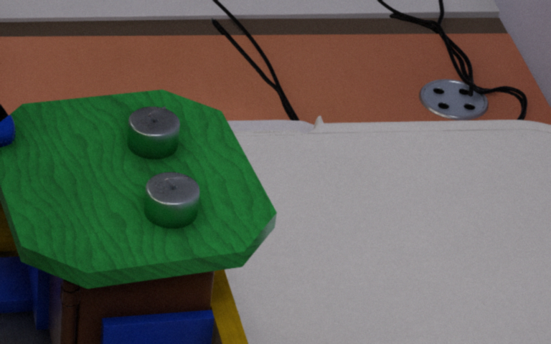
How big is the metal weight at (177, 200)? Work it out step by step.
Physical size ~ 2.4 cm
Edge pixels: (145, 198), (198, 202)
Size in pixels = sqrt((198 - 145)**2 + (202 - 198)**2) = 53 px
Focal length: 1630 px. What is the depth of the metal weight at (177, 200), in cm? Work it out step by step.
Distance = focal length * physical size / size in pixels = 1630 * 2.4 / 53 = 73.8 cm
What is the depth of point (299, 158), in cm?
104.3
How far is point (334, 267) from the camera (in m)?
0.96
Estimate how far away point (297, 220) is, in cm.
99.1
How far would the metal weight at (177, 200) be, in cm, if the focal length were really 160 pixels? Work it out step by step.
Distance = focal length * physical size / size in pixels = 160 * 2.4 / 53 = 7.2 cm
